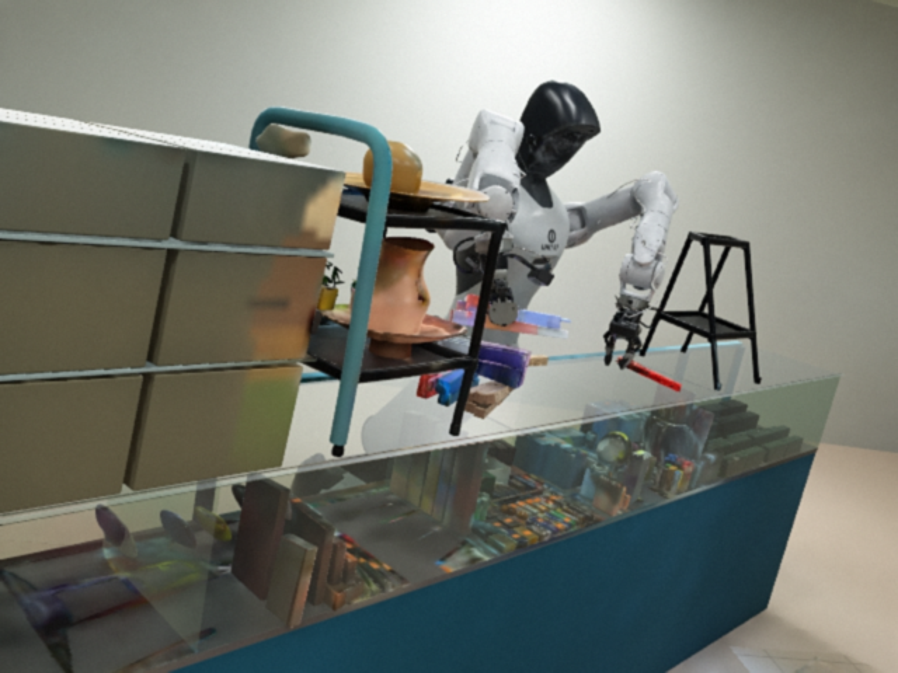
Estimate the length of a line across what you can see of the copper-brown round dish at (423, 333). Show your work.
Real span ~ 17.2 cm
Endpoints: (369, 347), (461, 325)
Apparent span = sqrt((461 - 369)**2 + (347 - 325)**2) = 95 px
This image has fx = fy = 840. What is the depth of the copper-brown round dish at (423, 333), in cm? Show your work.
Depth = focal length * real span / apparent span = 840 * 17.2 / 95 = 152.1 cm
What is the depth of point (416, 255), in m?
1.446
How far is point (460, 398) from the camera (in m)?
1.520
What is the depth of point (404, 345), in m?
1.483
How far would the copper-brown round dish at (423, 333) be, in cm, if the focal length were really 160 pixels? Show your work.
Depth = focal length * real span / apparent span = 160 * 17.2 / 95 = 29.0 cm
